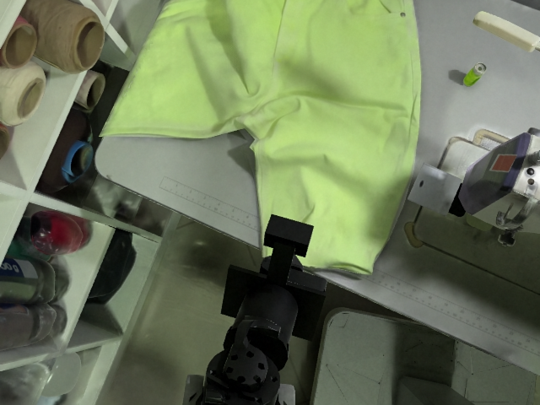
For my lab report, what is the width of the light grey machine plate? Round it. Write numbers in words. six centimetres
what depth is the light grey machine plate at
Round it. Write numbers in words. eighty-one centimetres
